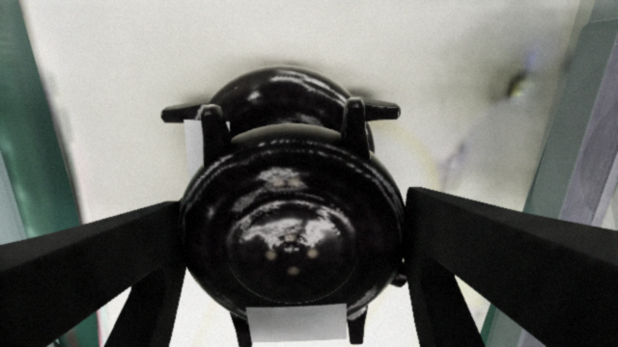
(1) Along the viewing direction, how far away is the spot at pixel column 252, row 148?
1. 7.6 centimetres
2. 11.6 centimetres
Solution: 1. 7.6 centimetres
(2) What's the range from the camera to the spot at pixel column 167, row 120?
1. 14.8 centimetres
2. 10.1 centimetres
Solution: 2. 10.1 centimetres
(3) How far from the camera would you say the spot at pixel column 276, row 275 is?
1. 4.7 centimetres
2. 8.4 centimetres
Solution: 2. 8.4 centimetres
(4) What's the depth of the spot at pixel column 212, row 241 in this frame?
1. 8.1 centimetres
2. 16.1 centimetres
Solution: 1. 8.1 centimetres
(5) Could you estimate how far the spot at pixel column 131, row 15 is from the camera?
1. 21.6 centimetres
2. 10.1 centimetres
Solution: 2. 10.1 centimetres
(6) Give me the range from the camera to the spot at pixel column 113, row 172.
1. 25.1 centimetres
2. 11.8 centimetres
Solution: 2. 11.8 centimetres
